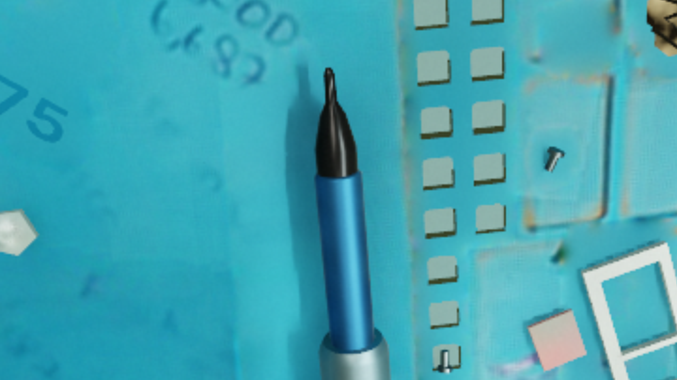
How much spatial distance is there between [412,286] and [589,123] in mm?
40

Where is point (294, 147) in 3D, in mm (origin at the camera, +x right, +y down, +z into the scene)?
(-7, -7, 119)

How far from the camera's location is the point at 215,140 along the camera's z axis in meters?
0.118

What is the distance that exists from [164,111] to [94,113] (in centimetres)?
1.1

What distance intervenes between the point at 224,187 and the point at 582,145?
2.31 inches

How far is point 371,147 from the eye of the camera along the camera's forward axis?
12.0 cm

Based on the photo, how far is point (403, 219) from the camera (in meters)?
0.124

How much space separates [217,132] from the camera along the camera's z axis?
0.118 m

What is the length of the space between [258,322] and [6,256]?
42 millimetres

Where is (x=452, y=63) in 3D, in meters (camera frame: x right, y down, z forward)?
(0.018, -0.020, 0.117)

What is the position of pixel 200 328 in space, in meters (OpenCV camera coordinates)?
(-0.024, 0.024, 0.128)

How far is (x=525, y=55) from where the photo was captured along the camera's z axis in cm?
11.7

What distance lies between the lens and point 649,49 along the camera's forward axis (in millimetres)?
119

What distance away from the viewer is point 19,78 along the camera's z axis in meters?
0.113

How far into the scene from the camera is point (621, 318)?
0.133 metres

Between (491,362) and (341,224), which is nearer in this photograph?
(341,224)

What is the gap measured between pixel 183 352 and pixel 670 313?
87 mm

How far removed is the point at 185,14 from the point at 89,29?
14mm

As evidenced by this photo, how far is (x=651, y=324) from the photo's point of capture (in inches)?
5.29
